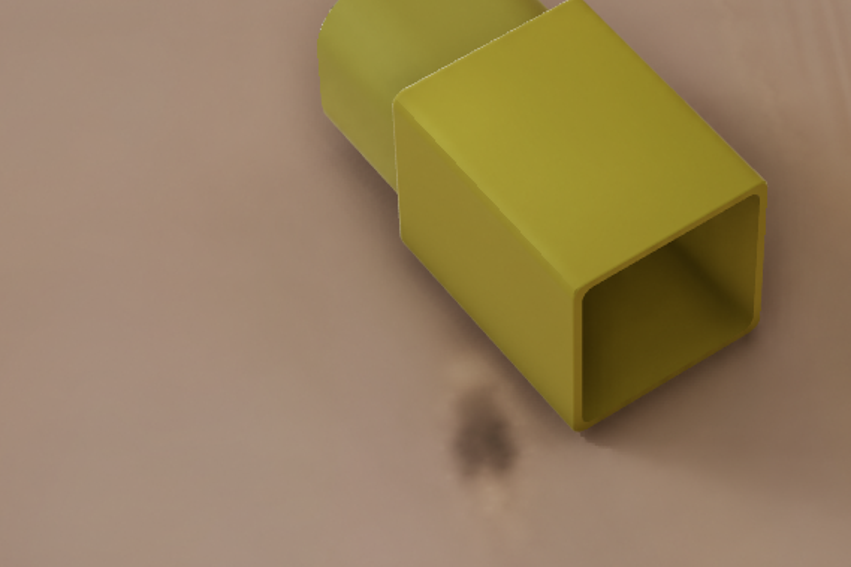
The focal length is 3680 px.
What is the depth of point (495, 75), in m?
0.482
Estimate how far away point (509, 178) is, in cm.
47.0
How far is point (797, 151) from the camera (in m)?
0.513
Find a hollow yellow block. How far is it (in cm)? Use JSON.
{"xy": [537, 175], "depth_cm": 47.1}
